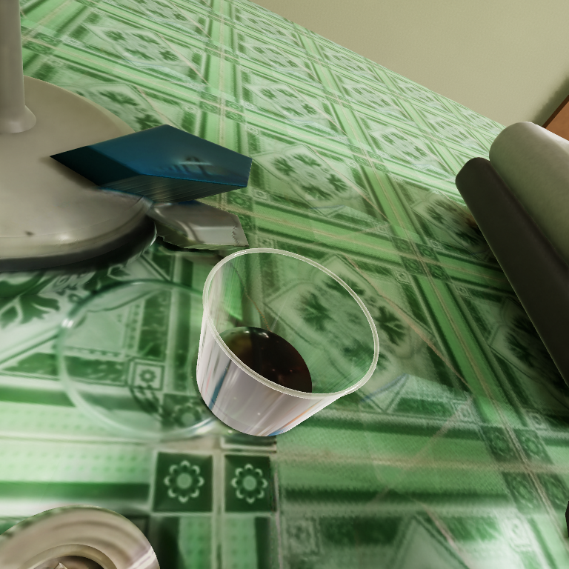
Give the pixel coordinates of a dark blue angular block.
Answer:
(175,171)

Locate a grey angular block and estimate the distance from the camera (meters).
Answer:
[168, 220], 0.383 meters

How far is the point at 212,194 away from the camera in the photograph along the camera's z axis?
15.07 inches

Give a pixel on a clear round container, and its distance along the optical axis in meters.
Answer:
(280, 365), 0.338 meters

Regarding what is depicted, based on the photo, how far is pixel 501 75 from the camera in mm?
1564

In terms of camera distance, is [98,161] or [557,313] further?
[557,313]

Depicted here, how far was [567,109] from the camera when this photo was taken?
1606mm

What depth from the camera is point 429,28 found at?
1.472 metres

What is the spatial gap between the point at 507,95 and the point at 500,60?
143 mm

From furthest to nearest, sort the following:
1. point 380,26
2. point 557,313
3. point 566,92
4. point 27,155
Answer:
point 566,92, point 380,26, point 557,313, point 27,155

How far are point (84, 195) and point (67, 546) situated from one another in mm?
245

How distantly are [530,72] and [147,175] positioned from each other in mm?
1781

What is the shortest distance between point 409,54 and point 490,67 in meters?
0.323

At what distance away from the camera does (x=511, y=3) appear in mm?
1410

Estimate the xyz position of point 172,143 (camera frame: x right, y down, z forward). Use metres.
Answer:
(-0.102, -0.129, 0.368)

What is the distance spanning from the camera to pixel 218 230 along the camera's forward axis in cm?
40.2

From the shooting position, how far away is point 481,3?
4.639 ft

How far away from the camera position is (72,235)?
1.015ft

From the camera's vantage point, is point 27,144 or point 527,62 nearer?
point 27,144

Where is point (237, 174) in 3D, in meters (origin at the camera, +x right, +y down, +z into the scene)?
(-0.044, -0.102, 0.374)
